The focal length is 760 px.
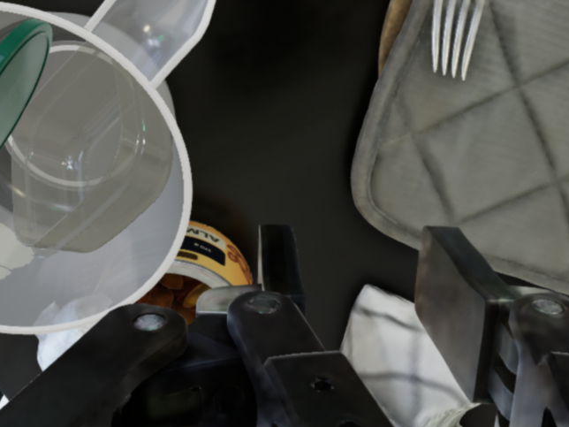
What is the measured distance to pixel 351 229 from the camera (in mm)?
413

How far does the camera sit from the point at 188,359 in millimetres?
117

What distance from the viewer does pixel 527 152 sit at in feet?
1.255

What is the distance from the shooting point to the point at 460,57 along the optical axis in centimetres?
36.5

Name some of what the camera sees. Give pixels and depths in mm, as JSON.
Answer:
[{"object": "green lid", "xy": [0, 83], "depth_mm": 309}]

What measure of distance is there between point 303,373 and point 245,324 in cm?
2.2

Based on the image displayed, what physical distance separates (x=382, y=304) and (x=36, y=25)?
22.4 cm

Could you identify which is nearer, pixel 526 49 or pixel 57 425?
pixel 57 425

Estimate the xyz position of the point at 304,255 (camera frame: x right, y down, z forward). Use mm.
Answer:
(11, 23, 416)

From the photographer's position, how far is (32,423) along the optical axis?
0.092 metres

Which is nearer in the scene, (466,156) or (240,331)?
(240,331)

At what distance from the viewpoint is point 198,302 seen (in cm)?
13.4

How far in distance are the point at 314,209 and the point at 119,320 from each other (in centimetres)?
29.5

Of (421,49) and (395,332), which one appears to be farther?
(395,332)

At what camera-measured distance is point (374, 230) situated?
1.357ft

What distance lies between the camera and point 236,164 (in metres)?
0.399

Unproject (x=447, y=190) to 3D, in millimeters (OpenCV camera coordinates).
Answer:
(81, -11, 386)

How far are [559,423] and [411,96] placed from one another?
11.27 inches
